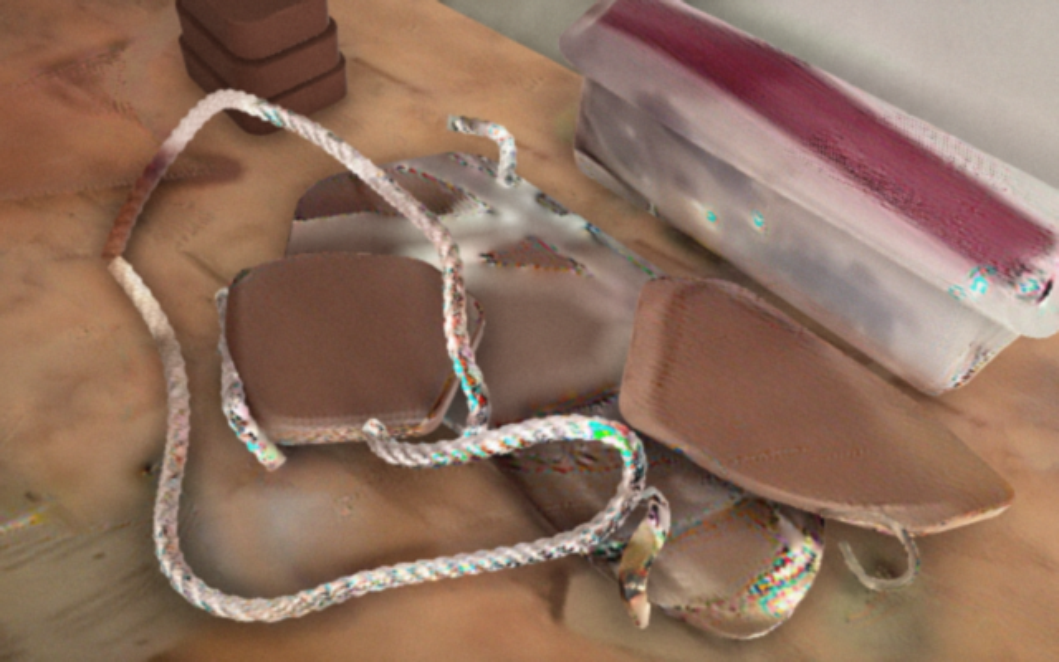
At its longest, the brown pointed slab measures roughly twelve centimetres.
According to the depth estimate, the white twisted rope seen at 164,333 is twenty-six centimetres from the camera.
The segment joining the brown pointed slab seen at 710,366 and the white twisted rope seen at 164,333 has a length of seventeen centimetres.
